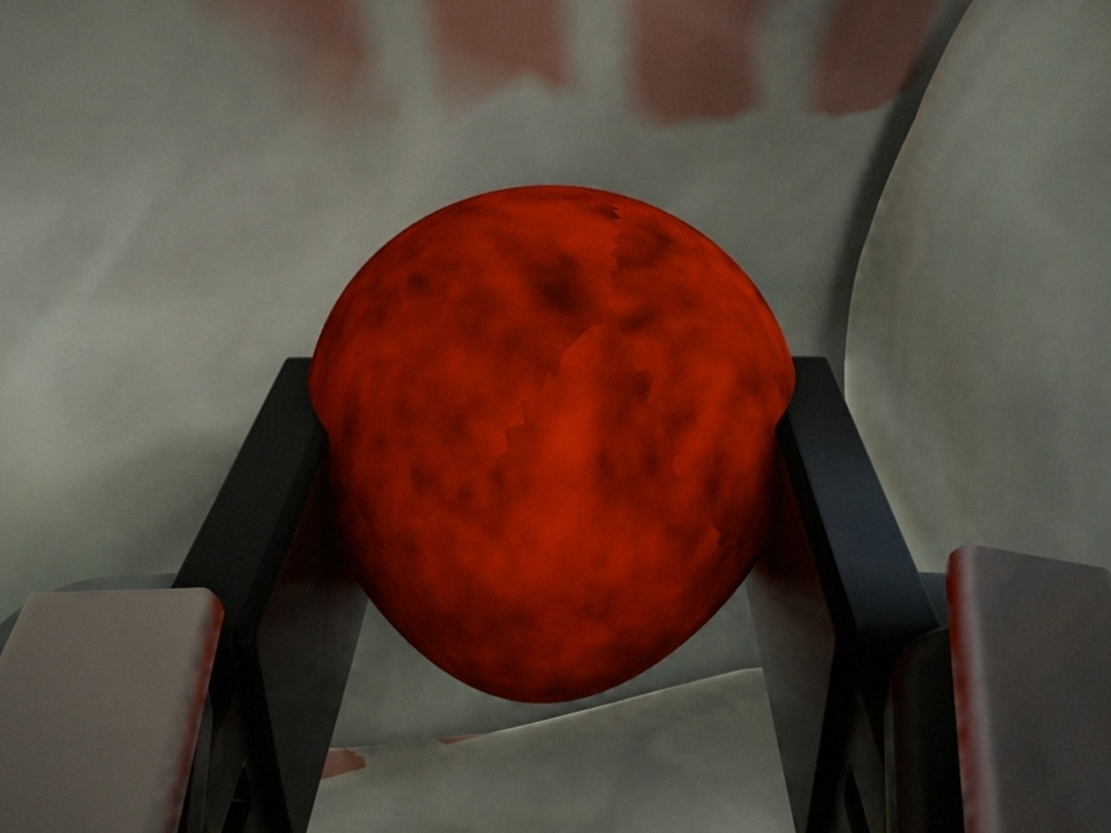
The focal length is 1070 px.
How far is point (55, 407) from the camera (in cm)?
14.7
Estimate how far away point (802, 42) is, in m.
0.170
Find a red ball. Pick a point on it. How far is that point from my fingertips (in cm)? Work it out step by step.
Where the fingertips would meet: pixel (557, 443), depth ≈ 10.4 cm
Red ball: pixel (567, 548), depth ≈ 7.3 cm
Ahead = object depth - fingertip depth = 7.3 - 10.4 = -3.1 cm
Right of the fingertips ≈ 0.1 cm
Down from the fingertips ≈ 0.5 cm
Distance = √(ahead² + right² + down²) = √((-3.1)² + 0.1² + 0.5²) = 3.1 cm
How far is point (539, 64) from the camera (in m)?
0.161
